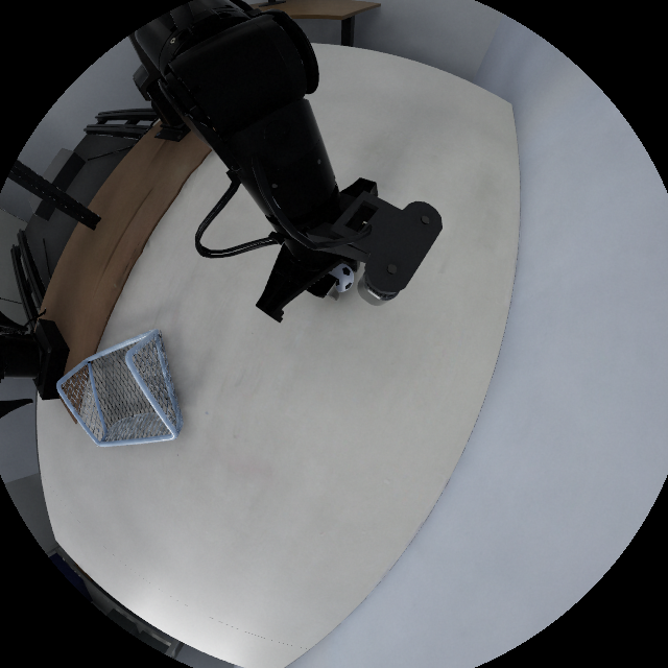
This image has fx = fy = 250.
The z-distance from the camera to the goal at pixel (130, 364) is 0.20 m.
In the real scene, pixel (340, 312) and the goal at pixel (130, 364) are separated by 0.25 m, point to point.
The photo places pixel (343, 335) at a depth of 0.30 m.
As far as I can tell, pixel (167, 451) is 0.28 m from the camera.
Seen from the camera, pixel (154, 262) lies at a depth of 0.31 m.
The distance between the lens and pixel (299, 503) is 0.28 m.
